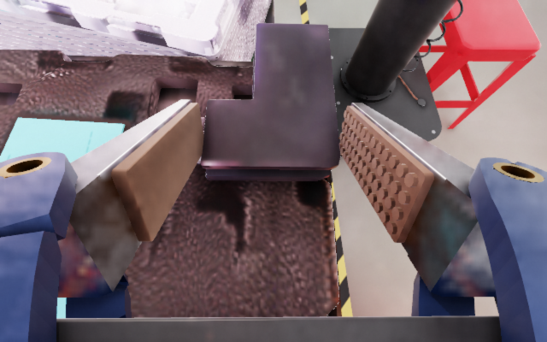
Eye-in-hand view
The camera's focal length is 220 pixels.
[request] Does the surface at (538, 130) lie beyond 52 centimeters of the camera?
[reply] Yes.
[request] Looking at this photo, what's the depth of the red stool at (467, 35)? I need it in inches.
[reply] Approx. 29.6 inches.
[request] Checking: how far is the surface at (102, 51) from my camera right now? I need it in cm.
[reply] Approx. 20.9 centimeters.
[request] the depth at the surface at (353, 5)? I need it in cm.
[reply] Approx. 143.1 centimeters.
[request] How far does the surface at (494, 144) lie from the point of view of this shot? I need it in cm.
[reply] Approx. 114.8 centimeters.
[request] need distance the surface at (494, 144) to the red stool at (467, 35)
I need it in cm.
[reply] Approx. 70.2 centimeters.
